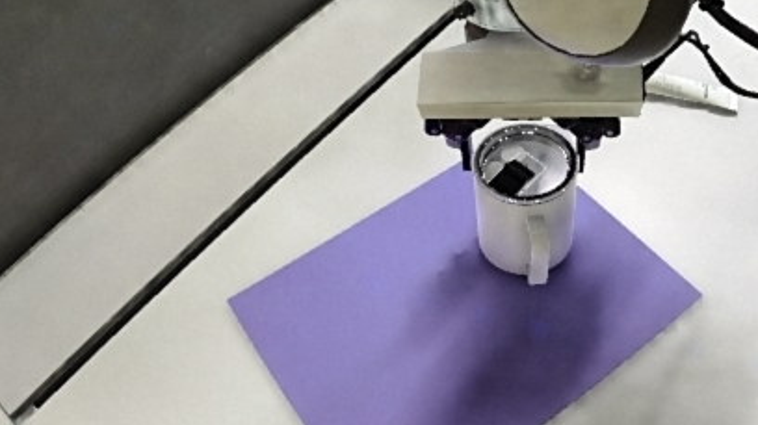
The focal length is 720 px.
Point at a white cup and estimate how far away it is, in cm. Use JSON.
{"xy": [513, 225], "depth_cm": 56.0}
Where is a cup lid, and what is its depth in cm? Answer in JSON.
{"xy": [517, 153], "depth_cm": 58.0}
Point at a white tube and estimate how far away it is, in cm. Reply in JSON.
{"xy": [712, 95], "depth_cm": 70.7}
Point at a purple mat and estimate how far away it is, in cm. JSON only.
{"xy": [430, 381], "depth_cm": 55.5}
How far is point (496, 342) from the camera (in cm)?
57.0
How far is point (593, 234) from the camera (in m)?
0.627
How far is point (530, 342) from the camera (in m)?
0.565
